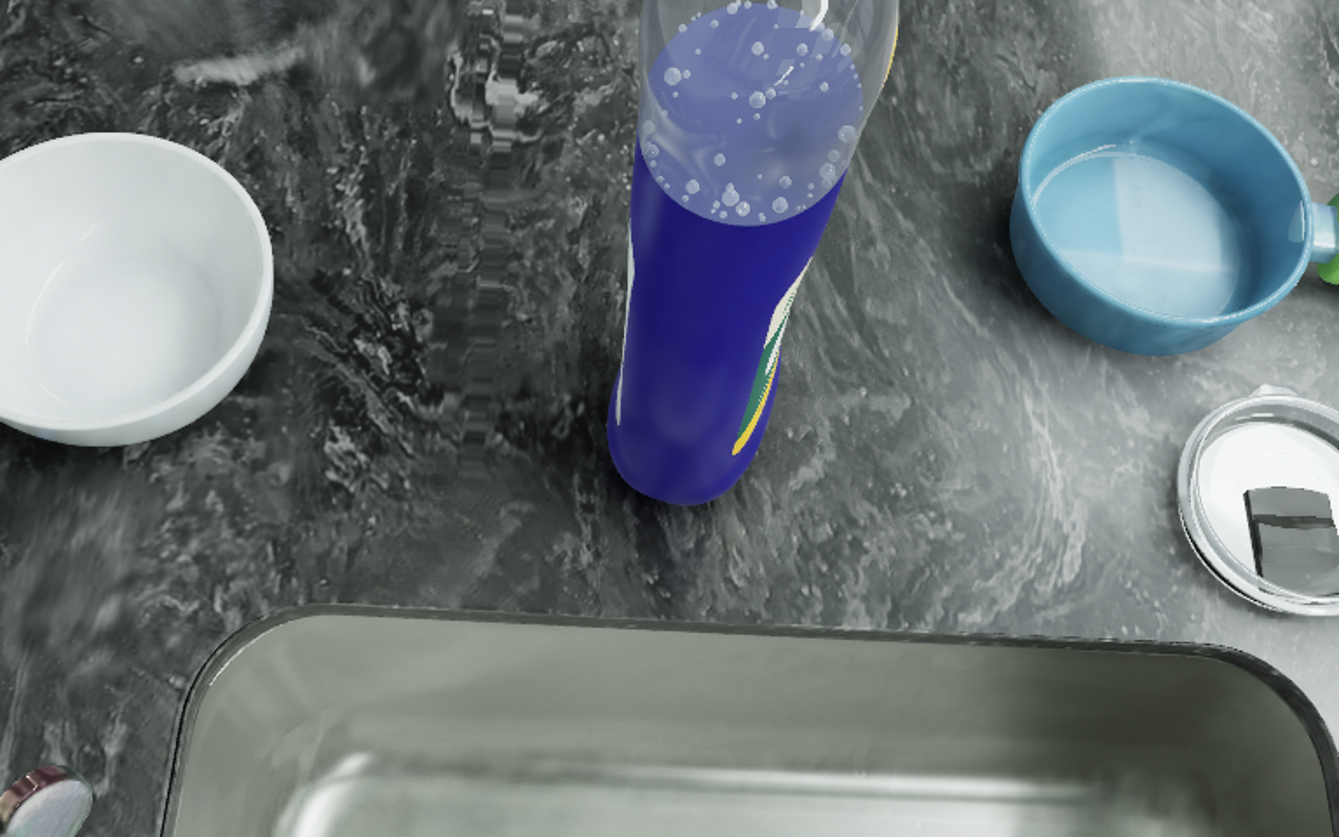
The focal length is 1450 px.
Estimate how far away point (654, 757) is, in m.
0.624
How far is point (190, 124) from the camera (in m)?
0.586
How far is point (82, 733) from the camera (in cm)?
47.9
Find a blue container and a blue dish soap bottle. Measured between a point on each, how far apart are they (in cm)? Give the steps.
Blue container: pixel (1132, 246), depth ≈ 59.1 cm
Blue dish soap bottle: pixel (715, 70), depth ≈ 33.0 cm
Difference across the image ≈ 17.8 cm
Depth difference = 59.1 - 33.0 = 26.1 cm
Distance = √(difference across the image² + depth difference²) = √(17.8² + 26.1²) = 31.6 cm
